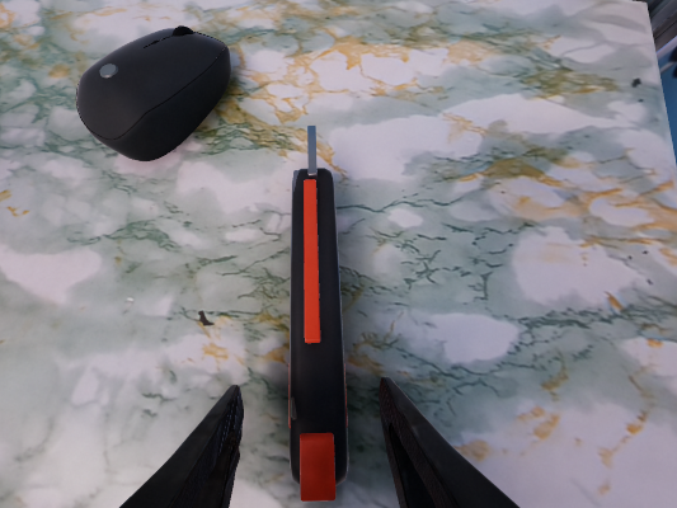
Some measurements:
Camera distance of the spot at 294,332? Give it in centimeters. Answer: It's 8.4 cm away.
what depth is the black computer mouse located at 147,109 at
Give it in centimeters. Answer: That's 10.8 cm.
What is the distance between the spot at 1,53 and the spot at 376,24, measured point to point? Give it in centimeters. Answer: Just about 28.0 cm.
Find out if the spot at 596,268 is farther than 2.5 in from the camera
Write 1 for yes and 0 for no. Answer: 1
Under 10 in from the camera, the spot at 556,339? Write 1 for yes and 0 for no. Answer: 1
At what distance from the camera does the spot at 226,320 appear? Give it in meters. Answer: The camera is 0.111 m from the spot at 226,320.
